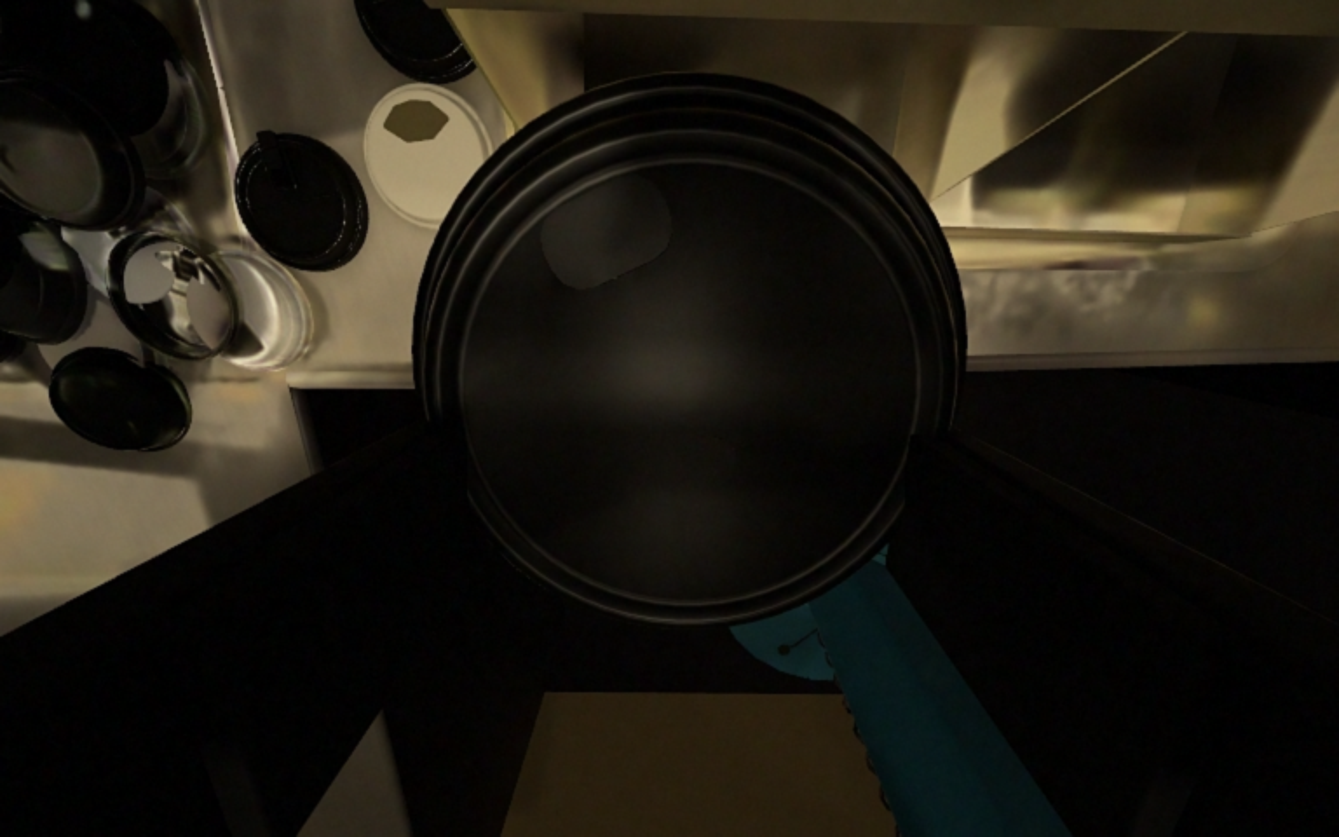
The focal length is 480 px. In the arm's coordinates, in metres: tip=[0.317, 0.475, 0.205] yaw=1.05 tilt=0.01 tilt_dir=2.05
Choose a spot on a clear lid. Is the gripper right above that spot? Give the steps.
Clear lid: pixel (258, 278)
Spot straight below the gripper: (675, 318)
Error right in the image ≈ -0.300 m
Error up in the image ≈ 0.024 m
Image right, in the arm's axes = (cos(yaw), sin(yaw)) = (cos(1.05), sin(1.05)) = (0.498, 0.867)
Image up, in the arm's axes = (-sin(yaw), cos(yaw)) = (-0.867, 0.498)
Move = error right * image right + error up * image up = -0.300 * (0.498, 0.867) + 0.024 * (-0.867, 0.498) = (-0.170, -0.248) m
Goal = tip + move = (0.317, 0.475) + (-0.170, -0.248) = (0.147, 0.227) m
Distance to move = sqrt((-0.170)^2 + (-0.248)^2) = 0.301 m
Lined up (within 0.02 m)? 0.301 >= 0.02, so no
